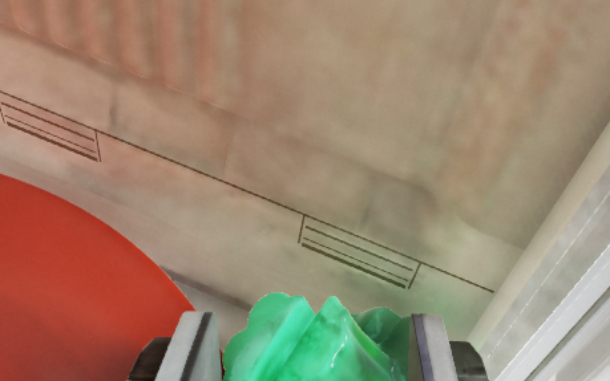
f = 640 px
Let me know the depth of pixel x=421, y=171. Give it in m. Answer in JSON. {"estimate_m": 0.157}
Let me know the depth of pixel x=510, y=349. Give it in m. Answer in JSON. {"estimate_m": 0.133}
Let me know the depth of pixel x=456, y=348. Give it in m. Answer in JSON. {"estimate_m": 0.126}
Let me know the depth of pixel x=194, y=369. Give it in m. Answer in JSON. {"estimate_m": 0.118}
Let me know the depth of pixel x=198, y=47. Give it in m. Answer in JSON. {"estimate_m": 0.159}
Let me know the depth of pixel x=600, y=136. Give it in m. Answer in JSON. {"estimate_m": 0.120}
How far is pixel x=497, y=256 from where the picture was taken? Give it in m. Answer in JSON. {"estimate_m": 0.156}
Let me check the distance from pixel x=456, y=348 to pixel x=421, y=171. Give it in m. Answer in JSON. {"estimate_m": 0.048}
